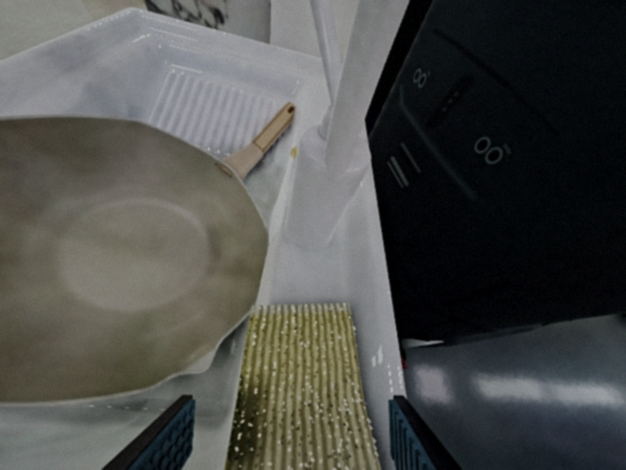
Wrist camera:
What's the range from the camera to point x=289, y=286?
About 185 mm.

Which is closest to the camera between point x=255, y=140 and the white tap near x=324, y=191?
The white tap near x=324, y=191.

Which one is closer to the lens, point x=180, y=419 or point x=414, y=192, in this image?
Point x=180, y=419.

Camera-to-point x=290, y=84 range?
About 432 mm.

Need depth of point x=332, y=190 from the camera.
About 136 mm.

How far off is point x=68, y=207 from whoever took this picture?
About 250 mm.

